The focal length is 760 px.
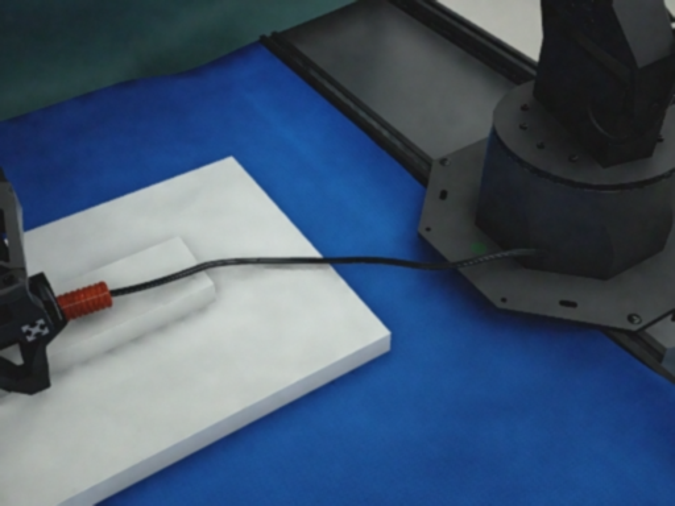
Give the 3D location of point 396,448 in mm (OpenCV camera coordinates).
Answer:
(34, 112, 435)

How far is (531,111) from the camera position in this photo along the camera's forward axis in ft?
1.65

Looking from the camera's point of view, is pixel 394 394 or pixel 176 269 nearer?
pixel 394 394

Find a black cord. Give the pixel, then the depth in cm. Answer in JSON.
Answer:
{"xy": [315, 261], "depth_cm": 51.5}

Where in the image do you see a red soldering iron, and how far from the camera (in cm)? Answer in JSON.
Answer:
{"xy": [92, 297], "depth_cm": 45.6}

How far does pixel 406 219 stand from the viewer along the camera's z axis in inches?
22.57

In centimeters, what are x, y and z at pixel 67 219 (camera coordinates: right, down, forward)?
(-19.7, -2.5, 55.6)

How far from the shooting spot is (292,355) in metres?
0.46

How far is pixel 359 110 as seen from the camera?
65.5 centimetres

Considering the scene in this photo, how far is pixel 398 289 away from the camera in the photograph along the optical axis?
0.53 m

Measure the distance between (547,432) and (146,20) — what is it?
52.0cm

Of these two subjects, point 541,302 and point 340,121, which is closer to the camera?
point 541,302

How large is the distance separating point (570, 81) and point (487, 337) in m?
0.17

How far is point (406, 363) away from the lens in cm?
47.9

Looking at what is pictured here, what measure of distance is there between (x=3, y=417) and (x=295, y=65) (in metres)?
0.41

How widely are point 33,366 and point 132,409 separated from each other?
6.0 centimetres

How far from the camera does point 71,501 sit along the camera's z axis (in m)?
0.40

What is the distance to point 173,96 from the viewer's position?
706 mm
